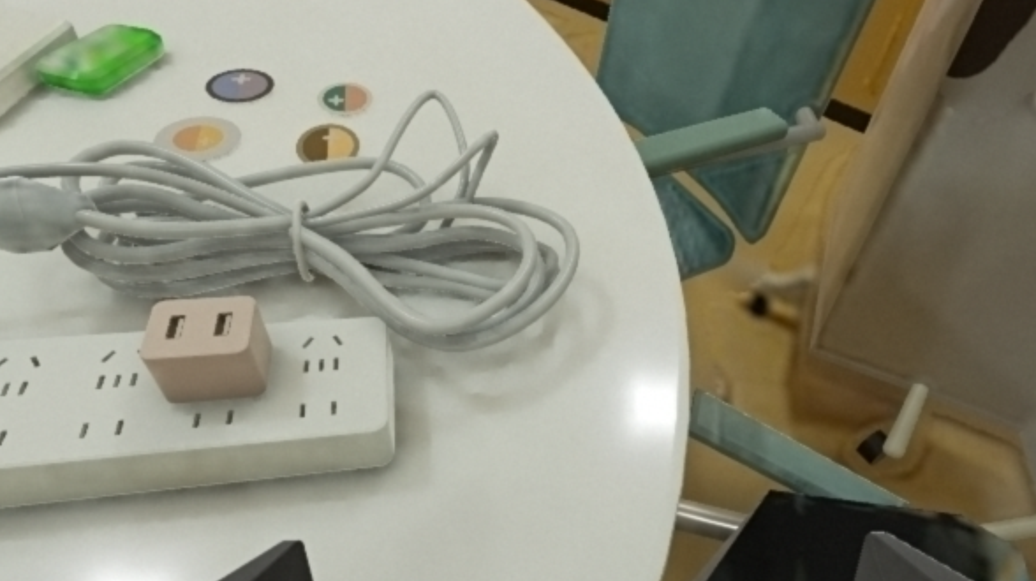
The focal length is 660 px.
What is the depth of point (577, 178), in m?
0.470
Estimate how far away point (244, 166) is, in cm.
43.8
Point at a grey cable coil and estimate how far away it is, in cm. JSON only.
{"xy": [159, 224], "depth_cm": 31.1}
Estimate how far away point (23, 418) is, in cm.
26.4
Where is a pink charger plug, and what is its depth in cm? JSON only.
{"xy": [214, 363], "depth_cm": 26.1}
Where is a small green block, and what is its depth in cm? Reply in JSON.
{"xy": [118, 46], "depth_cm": 48.6}
